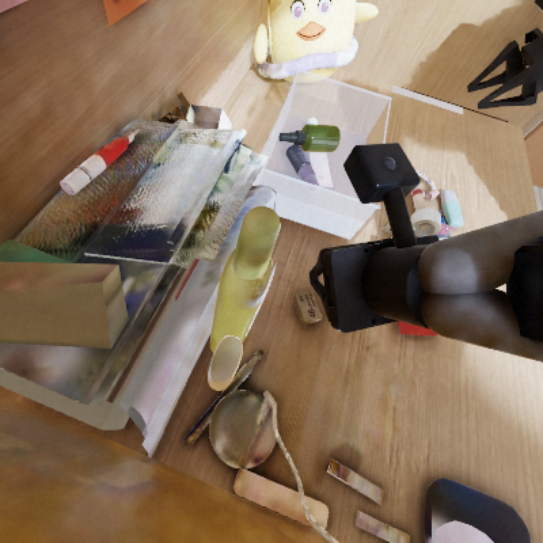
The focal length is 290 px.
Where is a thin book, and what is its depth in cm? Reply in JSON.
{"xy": [87, 373], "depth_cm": 18.5}
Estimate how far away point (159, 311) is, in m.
0.234
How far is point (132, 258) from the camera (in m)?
0.216
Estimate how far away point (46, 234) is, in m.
0.218
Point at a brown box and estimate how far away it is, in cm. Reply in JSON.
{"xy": [56, 307], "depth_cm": 15.3}
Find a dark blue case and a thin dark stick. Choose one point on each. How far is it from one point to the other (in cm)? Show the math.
Dark blue case: pixel (502, 523), depth ≈ 27.5 cm
Thin dark stick: pixel (192, 439), depth ≈ 28.6 cm
Offset in the image plane ≈ 30.8 cm
Depth offset = 28.6 − 27.5 = 1.1 cm
Distance = √(offset in the image plane² + depth offset²) = √(30.8² + 1.1²) = 30.8 cm
